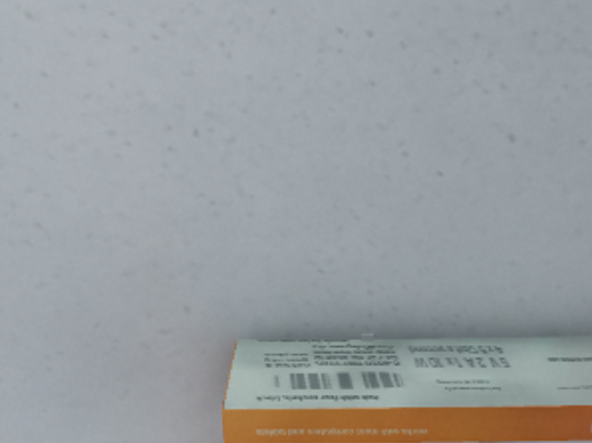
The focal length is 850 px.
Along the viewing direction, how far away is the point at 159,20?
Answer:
23.3 cm
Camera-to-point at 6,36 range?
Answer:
23.5 cm
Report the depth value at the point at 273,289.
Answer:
25.6 cm
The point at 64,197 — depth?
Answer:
24.9 cm
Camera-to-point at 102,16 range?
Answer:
23.3 cm
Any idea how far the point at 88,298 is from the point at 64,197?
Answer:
3.2 cm
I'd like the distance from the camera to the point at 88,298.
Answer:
25.8 cm
